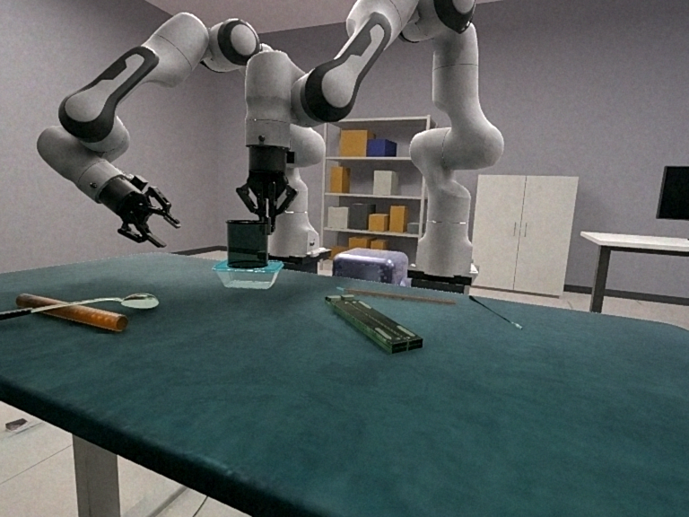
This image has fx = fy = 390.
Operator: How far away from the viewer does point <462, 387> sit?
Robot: 18 inches
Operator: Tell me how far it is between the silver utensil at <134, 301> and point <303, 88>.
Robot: 19 inches
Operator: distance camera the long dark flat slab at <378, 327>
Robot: 24 inches
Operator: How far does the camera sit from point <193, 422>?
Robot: 15 inches
